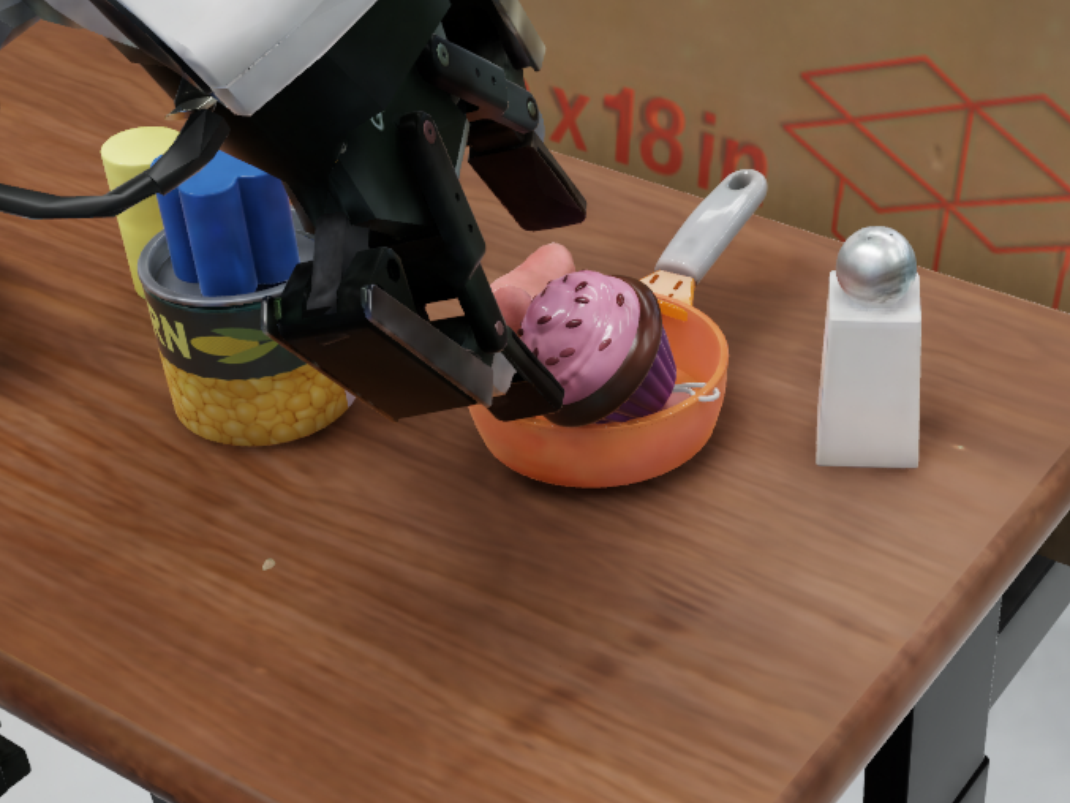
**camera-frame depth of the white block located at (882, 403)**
58.9 centimetres

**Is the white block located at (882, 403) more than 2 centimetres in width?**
Yep

